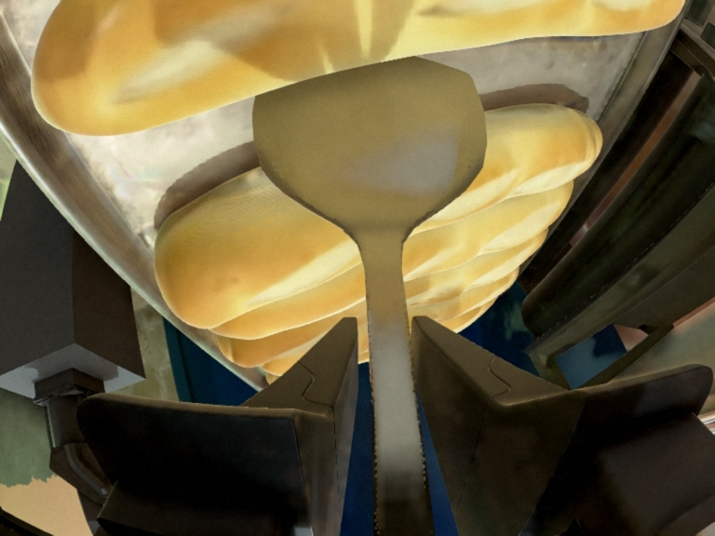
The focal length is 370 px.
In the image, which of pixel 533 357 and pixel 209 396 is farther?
pixel 209 396

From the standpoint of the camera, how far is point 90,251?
1.125ft

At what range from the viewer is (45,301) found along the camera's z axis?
0.271 m

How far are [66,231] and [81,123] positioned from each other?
318 mm

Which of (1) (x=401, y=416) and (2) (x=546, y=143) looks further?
(2) (x=546, y=143)

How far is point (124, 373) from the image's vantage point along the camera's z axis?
34.1 cm

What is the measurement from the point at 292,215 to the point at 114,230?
4.38 inches

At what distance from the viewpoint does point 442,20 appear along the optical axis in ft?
0.355

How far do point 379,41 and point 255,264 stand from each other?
0.387 ft

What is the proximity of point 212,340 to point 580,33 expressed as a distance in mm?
384

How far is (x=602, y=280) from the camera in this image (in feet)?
1.215

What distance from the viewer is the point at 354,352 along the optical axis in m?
0.083

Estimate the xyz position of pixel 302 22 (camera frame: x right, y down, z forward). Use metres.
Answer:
(-0.016, -0.072, 0.091)

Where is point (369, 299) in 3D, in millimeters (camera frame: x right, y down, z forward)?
(3, 9, 103)

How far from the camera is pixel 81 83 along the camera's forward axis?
0.074 meters

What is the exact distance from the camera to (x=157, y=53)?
0.079 meters

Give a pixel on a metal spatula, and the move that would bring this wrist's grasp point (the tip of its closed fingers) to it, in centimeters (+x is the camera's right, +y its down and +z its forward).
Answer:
[320, 144], offset (-2.1, -6.7, 2.8)
